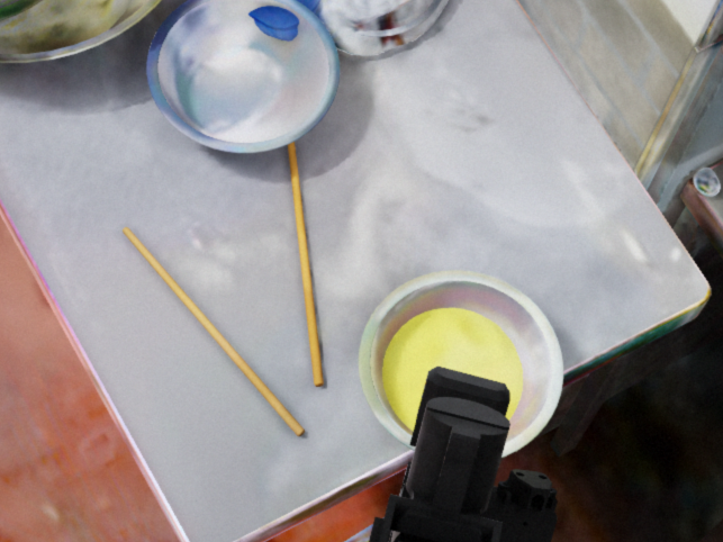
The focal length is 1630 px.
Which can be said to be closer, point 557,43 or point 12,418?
point 557,43

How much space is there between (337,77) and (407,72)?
0.304 ft

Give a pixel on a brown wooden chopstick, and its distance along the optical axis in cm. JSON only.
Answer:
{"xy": [156, 267], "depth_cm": 141.5}

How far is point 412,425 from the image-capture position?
1369mm

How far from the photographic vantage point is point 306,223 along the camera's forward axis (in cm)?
144.9

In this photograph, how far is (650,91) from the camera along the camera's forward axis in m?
1.408

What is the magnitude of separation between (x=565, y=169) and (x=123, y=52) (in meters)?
0.419

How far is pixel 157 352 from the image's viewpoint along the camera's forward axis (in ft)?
4.560

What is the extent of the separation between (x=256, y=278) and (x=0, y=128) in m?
0.271

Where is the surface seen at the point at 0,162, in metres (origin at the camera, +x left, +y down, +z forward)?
(0.320, -0.096, 1.452)

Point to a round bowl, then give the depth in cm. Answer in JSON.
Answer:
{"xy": [246, 98], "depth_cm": 149.4}

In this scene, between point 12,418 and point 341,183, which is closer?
point 341,183

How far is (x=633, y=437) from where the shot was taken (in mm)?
2240

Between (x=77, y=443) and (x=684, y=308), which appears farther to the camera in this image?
(x=77, y=443)

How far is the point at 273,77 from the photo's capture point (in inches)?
59.26

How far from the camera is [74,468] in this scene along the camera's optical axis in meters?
2.166

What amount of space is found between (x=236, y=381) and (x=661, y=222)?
412 millimetres

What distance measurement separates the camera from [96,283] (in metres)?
1.411

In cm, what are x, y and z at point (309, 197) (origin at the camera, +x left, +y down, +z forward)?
(4.6, -6.6, 146.0)
